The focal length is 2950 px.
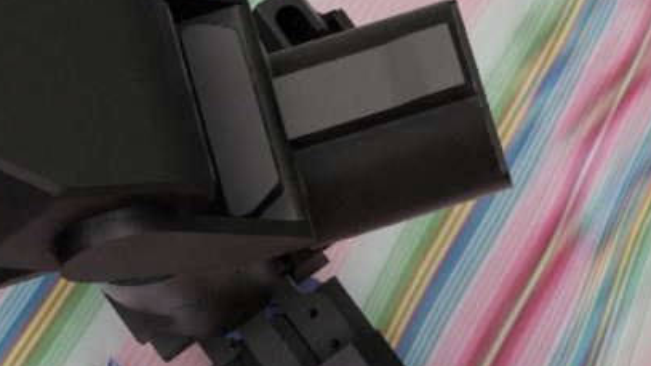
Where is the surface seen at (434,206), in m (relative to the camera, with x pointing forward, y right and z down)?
(0.828, 0.031, 0.007)

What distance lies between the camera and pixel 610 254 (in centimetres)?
107.5

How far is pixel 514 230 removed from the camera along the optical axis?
1.072m

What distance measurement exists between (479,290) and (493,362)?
28 millimetres

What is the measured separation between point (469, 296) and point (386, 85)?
273 millimetres

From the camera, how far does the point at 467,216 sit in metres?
1.075

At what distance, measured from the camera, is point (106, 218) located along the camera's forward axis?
2.467ft

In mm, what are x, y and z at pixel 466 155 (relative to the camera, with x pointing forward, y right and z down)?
(813, 39, -8)

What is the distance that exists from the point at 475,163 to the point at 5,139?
14.8 centimetres

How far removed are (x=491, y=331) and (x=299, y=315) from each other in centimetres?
14.7

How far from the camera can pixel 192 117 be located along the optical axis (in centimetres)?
76.7

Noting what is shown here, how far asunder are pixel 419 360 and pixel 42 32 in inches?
13.41

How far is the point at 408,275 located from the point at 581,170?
77 mm

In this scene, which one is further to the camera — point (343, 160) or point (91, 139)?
point (343, 160)

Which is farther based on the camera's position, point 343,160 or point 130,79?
point 343,160

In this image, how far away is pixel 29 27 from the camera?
746mm

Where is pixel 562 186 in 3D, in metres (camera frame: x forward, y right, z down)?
(1.081, 0.087, 0.001)

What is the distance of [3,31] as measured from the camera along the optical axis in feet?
2.435

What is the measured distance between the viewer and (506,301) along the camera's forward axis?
41.86 inches

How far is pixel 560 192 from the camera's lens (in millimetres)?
1080
